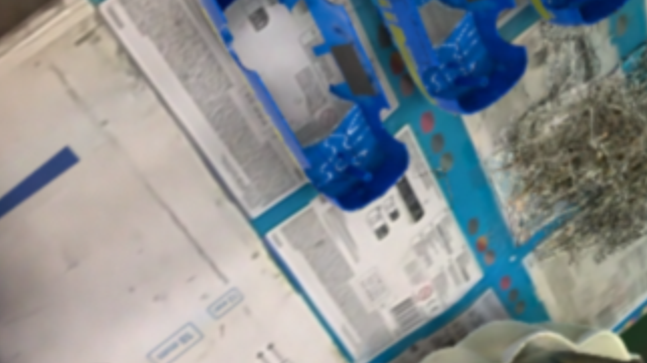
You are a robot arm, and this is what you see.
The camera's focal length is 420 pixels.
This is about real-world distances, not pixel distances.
d(pixel (420, 141), pixel (491, 349)) = 133 millimeters
closest between pixel (465, 327) and pixel (402, 215) = Pixel (402, 215)
pixel (334, 189) compared to pixel (420, 141), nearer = Pixel (334, 189)
farther from lens, pixel (324, 97) or pixel (491, 349) = Pixel (491, 349)
range pixel (334, 189) to pixel (402, 215) = 64 millimeters
pixel (414, 117) depth from viewpoint = 273 millimeters
pixel (465, 327) to pixel (324, 97) straight line = 208 millimeters
